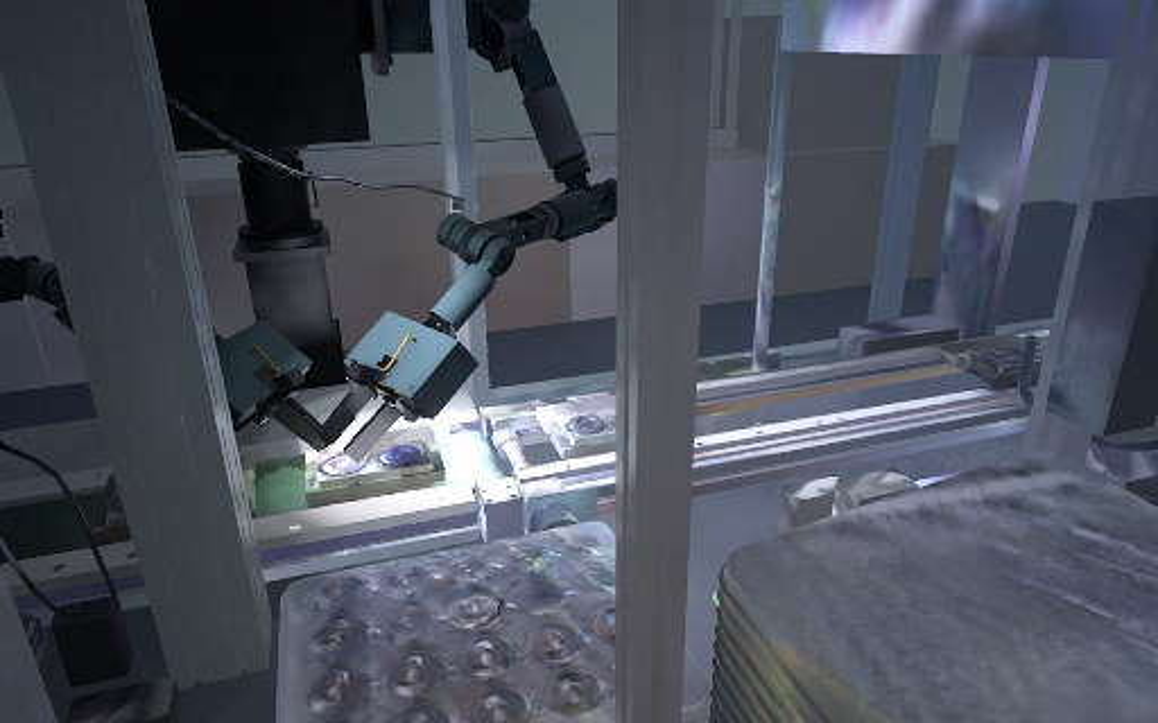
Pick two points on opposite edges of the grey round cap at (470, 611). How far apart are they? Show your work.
Physical span: about 4.5 cm
Endpoints: (447, 611), (497, 611)
Apparent span = 497 - 447 = 50 px
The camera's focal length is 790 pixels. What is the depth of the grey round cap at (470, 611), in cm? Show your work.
Distance from the camera = focal length * physical span / apparent span = 790 * 4.5 / 50 = 71.1 cm
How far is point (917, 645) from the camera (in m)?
0.454
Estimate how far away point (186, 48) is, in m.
1.114
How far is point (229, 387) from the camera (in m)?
0.875
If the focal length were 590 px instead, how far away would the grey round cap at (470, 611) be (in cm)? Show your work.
Distance from the camera = focal length * physical span / apparent span = 590 * 4.5 / 50 = 53.1 cm
